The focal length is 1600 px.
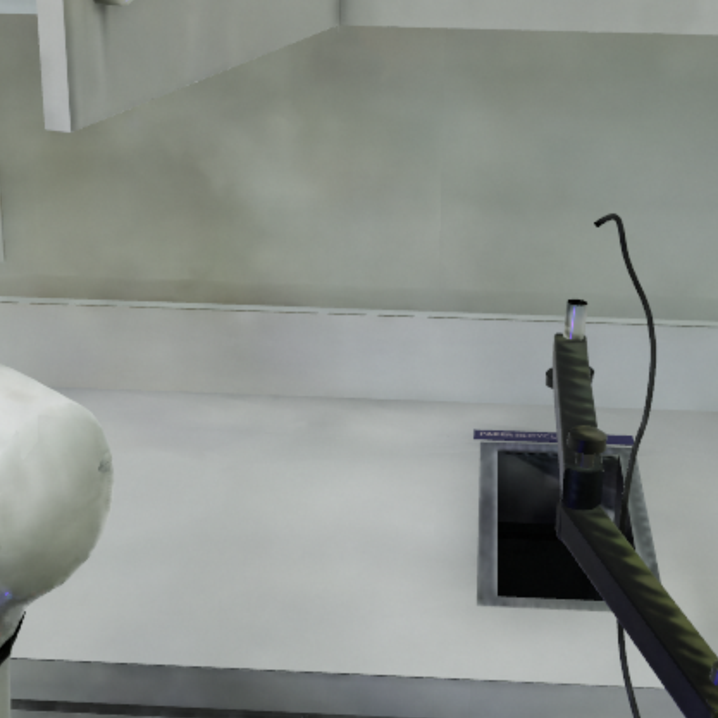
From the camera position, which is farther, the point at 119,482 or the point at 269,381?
the point at 269,381

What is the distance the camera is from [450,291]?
1.811 metres

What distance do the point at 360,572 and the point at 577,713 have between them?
10.10 inches

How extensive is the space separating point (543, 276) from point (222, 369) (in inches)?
15.02

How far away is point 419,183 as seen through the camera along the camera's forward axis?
5.804 feet

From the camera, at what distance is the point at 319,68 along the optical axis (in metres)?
1.731

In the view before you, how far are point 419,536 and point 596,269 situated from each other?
1.421 ft

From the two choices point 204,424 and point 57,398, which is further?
point 204,424

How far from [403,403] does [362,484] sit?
0.712ft

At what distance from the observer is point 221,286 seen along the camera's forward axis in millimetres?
1829

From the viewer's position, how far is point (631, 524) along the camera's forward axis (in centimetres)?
154.8

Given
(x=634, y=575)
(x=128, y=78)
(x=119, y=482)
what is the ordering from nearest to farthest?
(x=634, y=575)
(x=128, y=78)
(x=119, y=482)

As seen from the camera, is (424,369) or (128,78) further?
(424,369)

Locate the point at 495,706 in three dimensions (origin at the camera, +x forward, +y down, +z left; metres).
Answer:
(1.300, 0.284, -0.111)

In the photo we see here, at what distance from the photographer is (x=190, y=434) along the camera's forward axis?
1.739 meters

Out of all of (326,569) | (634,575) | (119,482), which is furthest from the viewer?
(119,482)

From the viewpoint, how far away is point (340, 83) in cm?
173.6

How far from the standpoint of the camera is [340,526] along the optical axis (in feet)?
5.058

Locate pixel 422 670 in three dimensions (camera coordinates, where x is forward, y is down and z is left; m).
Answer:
(1.304, 0.255, -0.052)

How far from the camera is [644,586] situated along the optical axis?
90.1cm

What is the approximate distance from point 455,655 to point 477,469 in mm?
364

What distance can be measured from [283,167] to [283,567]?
1.671 feet

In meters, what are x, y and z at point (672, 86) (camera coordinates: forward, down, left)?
(1.708, -0.292, -0.336)
